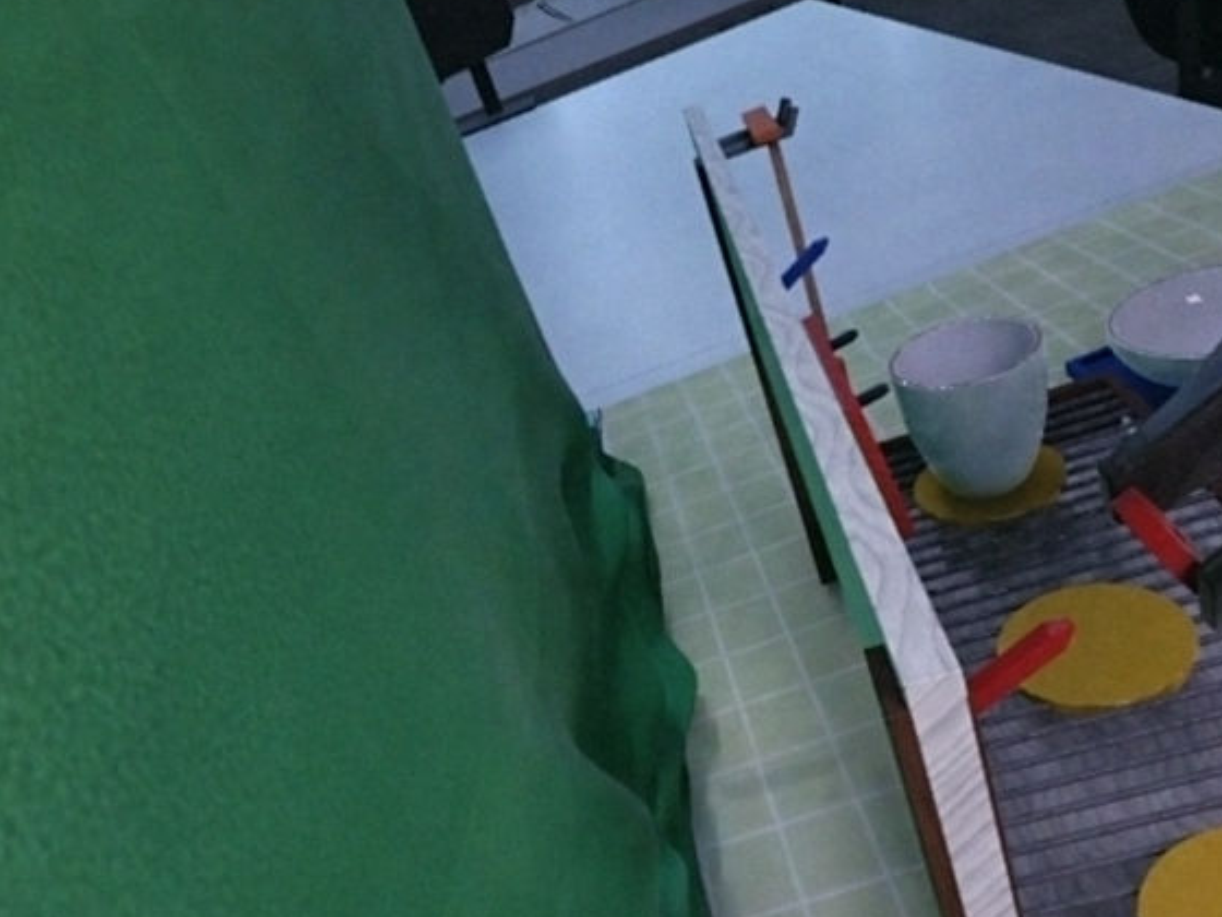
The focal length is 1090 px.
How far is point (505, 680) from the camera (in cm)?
35.2
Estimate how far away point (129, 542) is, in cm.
19.1
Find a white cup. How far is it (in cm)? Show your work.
Location: (952, 402)
Endpoints: (967, 319), (967, 497)
Apparent span = 497 - 319 = 178 px
Real span: about 9.1 cm
Depth = focal length * real span / apparent span = 1090 * 9.1 / 178 = 55.7 cm
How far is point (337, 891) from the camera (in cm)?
22.2
